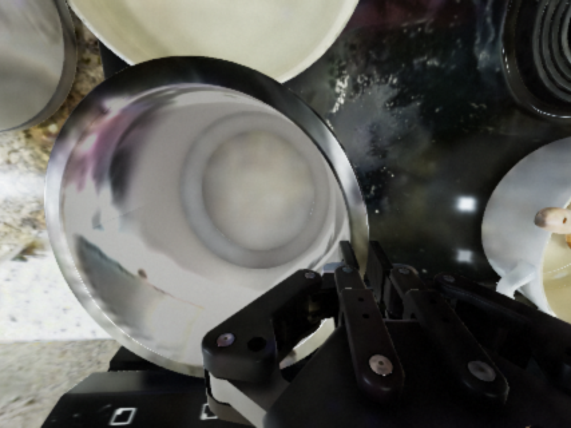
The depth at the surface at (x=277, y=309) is 0.09m.
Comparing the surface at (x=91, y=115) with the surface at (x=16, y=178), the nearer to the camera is the surface at (x=91, y=115).
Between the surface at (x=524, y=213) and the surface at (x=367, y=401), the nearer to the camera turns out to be the surface at (x=367, y=401).
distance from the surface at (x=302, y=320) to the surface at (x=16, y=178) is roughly 0.49m
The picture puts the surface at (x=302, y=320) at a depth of 0.12m.
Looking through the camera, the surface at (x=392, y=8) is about 0.28m away.
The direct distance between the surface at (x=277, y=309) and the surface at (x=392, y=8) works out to 0.36m.
